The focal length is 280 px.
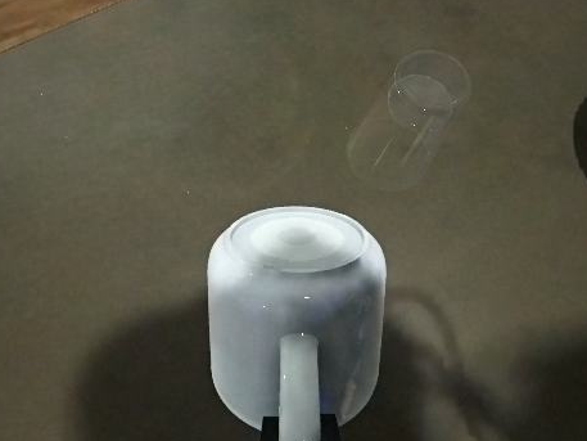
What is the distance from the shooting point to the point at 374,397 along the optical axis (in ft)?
0.645

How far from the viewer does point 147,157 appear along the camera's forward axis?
0.256 meters

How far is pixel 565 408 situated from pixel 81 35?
1.748ft

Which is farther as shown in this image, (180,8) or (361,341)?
(180,8)

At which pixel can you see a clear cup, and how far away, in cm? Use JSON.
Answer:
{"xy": [420, 90], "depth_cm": 18.3}

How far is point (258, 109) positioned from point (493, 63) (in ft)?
0.805

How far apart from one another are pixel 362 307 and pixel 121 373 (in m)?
0.196

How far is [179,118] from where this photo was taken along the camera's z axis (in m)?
0.270

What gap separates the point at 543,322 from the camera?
21.7 cm

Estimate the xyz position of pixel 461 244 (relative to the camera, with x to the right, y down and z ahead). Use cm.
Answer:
(14.2, 2.2, 23.7)

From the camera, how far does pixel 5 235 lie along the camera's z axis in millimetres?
230

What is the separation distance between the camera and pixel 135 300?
0.707 ft

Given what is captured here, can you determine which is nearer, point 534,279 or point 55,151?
point 534,279

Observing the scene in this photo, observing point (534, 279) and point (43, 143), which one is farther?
point (43, 143)

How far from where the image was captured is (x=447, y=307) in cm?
21.9

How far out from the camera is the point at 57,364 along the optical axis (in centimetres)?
19.9

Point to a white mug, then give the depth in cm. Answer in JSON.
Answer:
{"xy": [323, 359], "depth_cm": 9.9}

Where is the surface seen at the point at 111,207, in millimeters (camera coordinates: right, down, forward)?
(-153, -9, 240)

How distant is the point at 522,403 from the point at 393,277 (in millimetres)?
127
